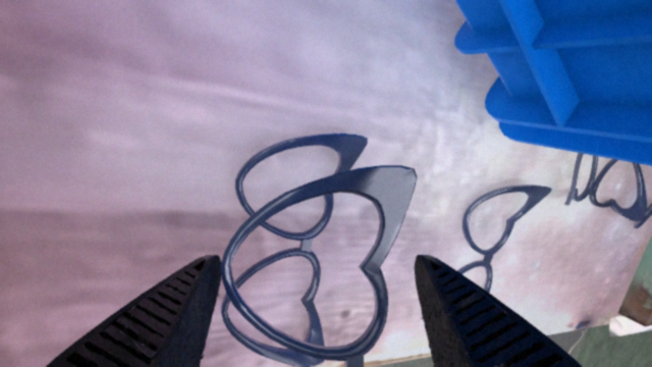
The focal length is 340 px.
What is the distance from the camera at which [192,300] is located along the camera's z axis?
9.4 centimetres

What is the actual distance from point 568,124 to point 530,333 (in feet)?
0.444

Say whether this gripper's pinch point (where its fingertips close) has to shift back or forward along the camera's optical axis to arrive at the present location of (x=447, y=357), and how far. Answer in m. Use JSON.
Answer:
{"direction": "back", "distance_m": 0.032}

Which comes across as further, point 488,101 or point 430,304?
point 488,101

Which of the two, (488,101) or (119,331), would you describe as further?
(488,101)

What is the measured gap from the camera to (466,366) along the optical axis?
0.079 meters

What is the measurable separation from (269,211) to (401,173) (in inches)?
1.71

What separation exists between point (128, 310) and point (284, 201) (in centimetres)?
5.1

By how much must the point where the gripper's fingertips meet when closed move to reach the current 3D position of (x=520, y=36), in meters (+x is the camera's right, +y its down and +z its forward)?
(0.087, -0.086, 0.026)

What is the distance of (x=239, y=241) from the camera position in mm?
109

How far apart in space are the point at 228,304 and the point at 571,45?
20.1 cm

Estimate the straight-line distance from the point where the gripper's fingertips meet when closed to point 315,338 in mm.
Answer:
109

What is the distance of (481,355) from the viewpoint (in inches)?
3.13

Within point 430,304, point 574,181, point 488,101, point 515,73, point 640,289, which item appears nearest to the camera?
point 430,304

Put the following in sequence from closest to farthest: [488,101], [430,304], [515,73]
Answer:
[430,304], [515,73], [488,101]

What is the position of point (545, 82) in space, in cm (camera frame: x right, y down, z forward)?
(10.4, -4.8, 16.2)

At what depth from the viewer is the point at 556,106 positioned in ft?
0.560

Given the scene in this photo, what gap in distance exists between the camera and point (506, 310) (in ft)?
0.299

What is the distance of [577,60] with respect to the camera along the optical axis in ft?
0.516

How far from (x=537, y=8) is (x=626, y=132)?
0.069m

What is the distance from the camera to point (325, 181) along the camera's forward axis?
4.20 inches

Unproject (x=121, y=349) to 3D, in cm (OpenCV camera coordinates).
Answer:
(-4.8, 3.9, 8.1)

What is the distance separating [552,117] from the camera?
0.184 meters

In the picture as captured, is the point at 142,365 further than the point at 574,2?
No

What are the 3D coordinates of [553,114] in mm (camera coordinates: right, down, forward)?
(117, -35, 175)

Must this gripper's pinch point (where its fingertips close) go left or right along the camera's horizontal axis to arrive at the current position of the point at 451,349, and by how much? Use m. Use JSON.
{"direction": "right", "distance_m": 0.035}
